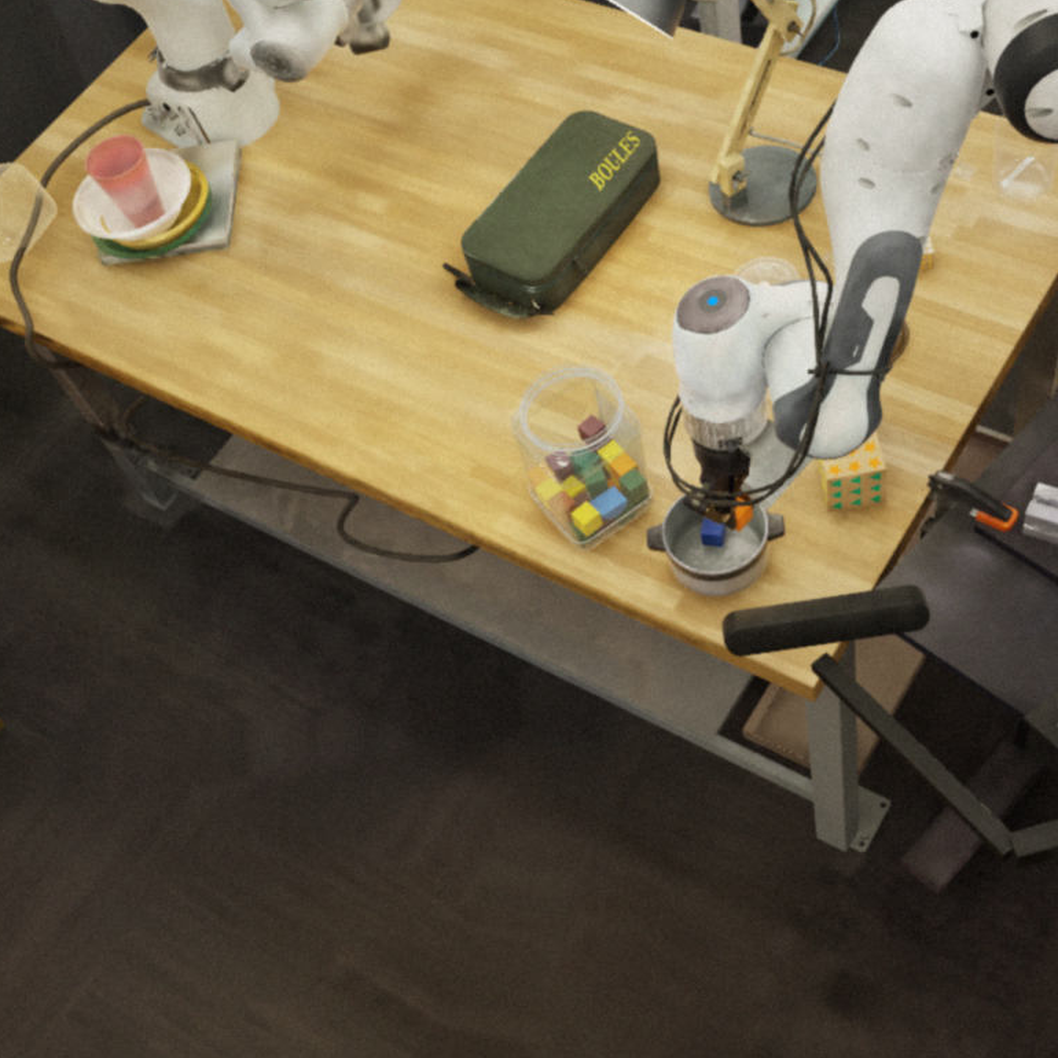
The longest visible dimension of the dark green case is thirty-four centimetres.
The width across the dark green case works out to seventeen centimetres.
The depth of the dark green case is two hundred seven centimetres.
